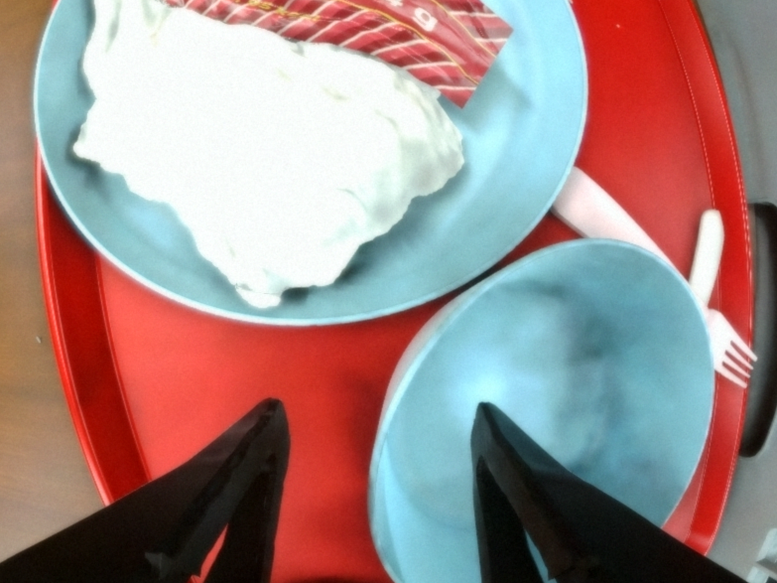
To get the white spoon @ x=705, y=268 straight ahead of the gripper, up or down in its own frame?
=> up
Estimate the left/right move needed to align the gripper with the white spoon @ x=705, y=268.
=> 0.153m right
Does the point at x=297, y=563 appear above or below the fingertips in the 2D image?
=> below
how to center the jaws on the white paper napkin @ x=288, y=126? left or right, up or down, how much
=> 0.024m left, 0.065m up
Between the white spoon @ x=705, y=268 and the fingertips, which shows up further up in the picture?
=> the white spoon @ x=705, y=268
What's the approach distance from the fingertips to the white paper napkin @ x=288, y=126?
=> 0.036m
